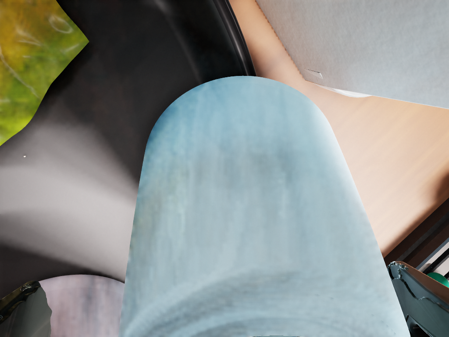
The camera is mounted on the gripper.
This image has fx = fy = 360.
the spot at pixel <84, 37> gripper-relative location (inches; use signs: + is right and up and forward): -1, 2, 2
the spot at pixel <79, 102> left-right relation to gripper: left
gap fingertips the spot at pixel <19, 194> (inches): 3
end effector approach offset of the spot at pixel <79, 102> (inches): 2
